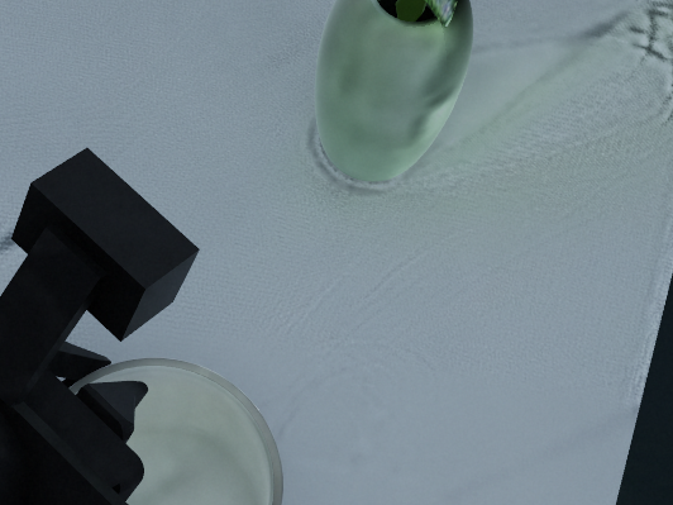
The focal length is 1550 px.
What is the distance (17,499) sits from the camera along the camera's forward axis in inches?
16.68

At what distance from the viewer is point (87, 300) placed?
1.301ft

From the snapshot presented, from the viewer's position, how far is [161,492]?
0.581 m

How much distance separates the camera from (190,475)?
1.918 feet

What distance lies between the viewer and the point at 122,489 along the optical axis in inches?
17.12

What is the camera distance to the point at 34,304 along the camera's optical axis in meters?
0.400

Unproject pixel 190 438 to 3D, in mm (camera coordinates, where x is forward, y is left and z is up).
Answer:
(586, 56, -71)

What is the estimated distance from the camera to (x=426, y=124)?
1.895ft

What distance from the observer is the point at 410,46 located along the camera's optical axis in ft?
1.738

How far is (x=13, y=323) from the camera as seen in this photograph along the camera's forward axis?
0.404 meters
